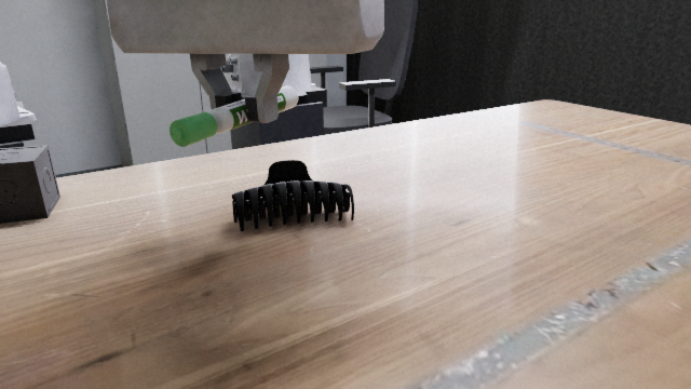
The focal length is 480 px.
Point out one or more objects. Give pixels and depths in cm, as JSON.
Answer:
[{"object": "green cap", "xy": [181, 134], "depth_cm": 28.3}]

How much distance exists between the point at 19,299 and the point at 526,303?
0.33 m

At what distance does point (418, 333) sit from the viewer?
28.2cm

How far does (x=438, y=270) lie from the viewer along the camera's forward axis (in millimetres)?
348

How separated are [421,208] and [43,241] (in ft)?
1.07

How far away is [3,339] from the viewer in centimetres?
27.6

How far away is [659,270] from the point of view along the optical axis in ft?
1.14

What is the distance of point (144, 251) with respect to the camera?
37.5 cm

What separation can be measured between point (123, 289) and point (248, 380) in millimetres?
132

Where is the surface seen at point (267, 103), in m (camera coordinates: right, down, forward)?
(-0.053, -0.062, 0.324)

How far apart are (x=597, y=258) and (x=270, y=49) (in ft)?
0.93

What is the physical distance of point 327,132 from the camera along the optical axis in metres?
2.30

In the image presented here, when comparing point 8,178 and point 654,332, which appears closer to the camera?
point 654,332

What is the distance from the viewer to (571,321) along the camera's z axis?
293 millimetres

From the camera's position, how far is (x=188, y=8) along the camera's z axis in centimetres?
30.9

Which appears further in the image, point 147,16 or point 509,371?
point 147,16

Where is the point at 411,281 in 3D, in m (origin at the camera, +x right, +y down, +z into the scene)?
(0.046, 0.061, 0.335)

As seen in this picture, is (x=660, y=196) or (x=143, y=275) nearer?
(x=143, y=275)
